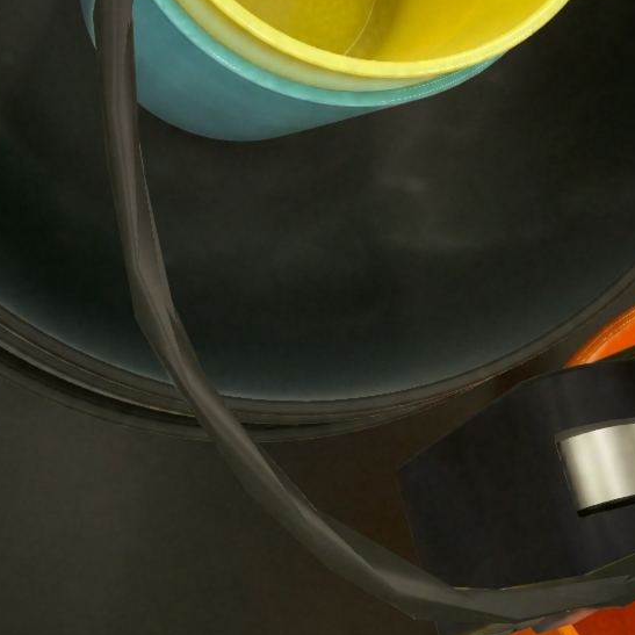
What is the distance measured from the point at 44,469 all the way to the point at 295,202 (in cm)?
7.2

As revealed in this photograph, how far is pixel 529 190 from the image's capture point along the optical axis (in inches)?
21.95

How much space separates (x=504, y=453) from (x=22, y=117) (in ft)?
0.596

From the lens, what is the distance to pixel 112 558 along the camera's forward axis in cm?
58.5

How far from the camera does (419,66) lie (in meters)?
0.463

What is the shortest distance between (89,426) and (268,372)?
71 mm

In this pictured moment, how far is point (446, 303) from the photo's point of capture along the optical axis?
1.785 feet

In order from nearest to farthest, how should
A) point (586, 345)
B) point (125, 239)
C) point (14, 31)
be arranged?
point (125, 239), point (586, 345), point (14, 31)

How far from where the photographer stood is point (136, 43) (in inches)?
20.13

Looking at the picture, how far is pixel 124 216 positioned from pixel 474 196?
259 millimetres

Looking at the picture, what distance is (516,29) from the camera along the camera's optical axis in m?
0.468

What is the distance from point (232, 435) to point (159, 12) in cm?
17.4

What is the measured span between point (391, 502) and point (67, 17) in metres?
0.115

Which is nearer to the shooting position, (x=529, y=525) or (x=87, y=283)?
(x=529, y=525)

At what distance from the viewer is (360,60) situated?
1.512ft

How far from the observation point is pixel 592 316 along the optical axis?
0.510m

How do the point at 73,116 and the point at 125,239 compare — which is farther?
the point at 73,116

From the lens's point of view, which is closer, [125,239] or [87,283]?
[125,239]

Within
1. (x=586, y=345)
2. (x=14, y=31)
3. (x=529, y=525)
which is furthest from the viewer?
(x=14, y=31)

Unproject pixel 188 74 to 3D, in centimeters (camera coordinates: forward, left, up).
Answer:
(50.0, 2.1, 3.9)

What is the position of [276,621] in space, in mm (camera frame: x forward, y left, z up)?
(590, 8, -58)

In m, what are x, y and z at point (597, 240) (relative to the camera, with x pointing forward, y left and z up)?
(0.534, -0.048, 0.013)

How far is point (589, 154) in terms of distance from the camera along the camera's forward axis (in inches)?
21.78
